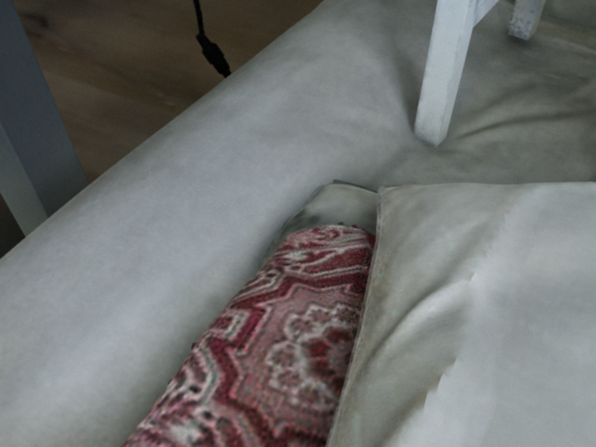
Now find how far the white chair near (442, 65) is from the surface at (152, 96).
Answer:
Around 938 millimeters
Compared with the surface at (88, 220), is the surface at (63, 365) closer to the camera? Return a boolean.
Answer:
True
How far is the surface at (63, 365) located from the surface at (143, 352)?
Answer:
Around 57 millimeters
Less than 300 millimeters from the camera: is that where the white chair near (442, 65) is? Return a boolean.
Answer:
False
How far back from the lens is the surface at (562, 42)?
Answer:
Around 810 millimeters
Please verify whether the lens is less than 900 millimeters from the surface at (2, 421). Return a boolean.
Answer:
True
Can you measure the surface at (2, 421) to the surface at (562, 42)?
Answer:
Around 778 millimeters
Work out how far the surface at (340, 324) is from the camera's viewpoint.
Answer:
Around 377 millimeters
